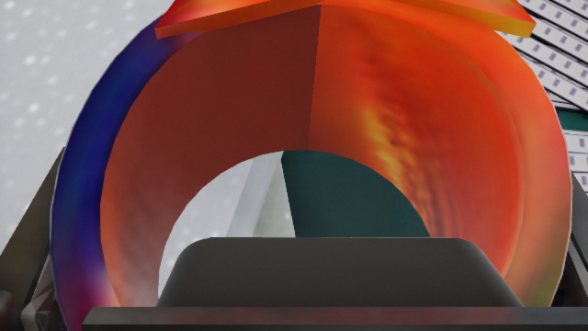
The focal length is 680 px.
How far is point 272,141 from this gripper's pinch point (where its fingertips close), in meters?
0.027

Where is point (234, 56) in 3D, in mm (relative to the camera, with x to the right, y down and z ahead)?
(-10, -19, 120)

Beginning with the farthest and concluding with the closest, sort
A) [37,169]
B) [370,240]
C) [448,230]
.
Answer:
[37,169], [448,230], [370,240]

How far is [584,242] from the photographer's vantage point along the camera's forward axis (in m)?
0.107

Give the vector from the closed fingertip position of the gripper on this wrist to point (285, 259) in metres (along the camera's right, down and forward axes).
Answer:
(-0.003, 0.003, -0.084)

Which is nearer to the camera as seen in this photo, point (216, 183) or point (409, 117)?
point (409, 117)

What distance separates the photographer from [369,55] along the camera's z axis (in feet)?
0.402

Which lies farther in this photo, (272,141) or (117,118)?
(272,141)

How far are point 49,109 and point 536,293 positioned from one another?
0.190 meters

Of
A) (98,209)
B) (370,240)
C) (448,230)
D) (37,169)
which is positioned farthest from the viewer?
(37,169)

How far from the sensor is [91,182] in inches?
3.83

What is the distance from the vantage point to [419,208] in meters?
0.153

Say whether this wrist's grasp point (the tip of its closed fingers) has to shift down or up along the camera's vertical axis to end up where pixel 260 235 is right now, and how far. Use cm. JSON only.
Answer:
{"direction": "down", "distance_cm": 2.7}

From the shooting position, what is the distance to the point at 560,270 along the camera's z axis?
9.3 centimetres

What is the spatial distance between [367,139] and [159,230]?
48 millimetres

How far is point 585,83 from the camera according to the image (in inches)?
14.35

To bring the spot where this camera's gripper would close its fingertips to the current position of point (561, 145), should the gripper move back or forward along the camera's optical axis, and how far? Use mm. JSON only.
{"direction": "back", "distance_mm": 30}

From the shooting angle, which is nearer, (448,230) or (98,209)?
(98,209)

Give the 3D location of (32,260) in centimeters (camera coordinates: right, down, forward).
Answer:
(-3.9, 1.4, 10.3)

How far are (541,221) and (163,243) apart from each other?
83mm

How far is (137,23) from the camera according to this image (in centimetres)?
25.0

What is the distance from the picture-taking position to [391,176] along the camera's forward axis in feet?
0.510

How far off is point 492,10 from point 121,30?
17.2 cm

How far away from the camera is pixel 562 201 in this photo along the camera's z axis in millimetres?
97

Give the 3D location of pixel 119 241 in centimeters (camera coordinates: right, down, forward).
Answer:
(-2.8, 1.2, 10.9)

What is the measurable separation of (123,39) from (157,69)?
0.492 feet
